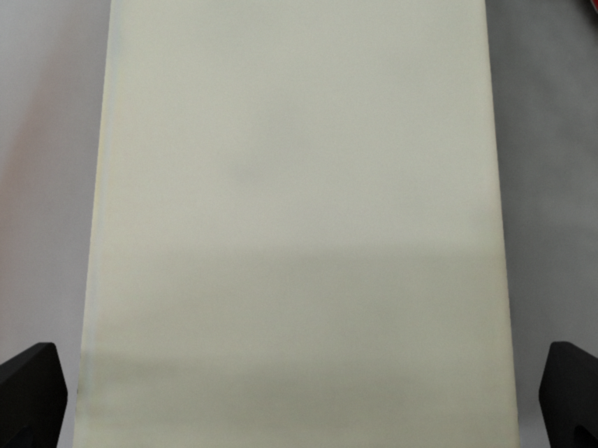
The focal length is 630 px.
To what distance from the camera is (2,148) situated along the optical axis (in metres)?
0.209

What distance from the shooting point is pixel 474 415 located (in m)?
0.106

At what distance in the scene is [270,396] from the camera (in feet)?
0.351

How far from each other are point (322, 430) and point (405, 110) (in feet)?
0.198

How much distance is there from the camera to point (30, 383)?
103 millimetres

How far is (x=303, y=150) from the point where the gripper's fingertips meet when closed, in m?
0.041

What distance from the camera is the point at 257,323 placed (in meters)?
0.110

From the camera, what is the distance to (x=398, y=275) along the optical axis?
112mm

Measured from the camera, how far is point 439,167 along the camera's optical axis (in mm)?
117

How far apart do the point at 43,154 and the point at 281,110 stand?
12.0cm

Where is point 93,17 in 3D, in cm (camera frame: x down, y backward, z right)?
(-7.3, -22.1, -7.2)

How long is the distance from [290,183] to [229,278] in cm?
2.1

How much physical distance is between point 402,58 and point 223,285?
0.056 m

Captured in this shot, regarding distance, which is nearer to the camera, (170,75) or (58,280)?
(170,75)

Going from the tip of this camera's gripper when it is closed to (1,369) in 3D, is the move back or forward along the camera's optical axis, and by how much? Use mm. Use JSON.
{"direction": "back", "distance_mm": 17}

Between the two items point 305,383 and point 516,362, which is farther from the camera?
point 516,362

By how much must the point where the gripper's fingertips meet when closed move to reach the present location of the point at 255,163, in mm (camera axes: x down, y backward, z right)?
(-38, -1, -9)

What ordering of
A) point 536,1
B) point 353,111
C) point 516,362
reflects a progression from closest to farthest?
point 353,111
point 516,362
point 536,1

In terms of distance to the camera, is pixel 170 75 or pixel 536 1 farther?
pixel 536 1

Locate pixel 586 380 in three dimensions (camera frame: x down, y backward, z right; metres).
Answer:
(0.025, -0.099, 0.045)

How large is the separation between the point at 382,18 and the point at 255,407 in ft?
0.257

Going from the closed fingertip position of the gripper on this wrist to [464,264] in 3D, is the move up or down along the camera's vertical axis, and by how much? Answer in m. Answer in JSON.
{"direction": "up", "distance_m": 0.020}

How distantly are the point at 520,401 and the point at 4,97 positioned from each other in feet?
0.636

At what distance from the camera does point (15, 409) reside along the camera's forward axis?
9.8 cm

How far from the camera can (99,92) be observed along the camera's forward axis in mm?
213

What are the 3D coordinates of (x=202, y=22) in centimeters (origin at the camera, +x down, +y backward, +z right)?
(-4.0, -12.5, -1.9)

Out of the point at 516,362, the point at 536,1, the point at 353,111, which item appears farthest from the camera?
the point at 536,1
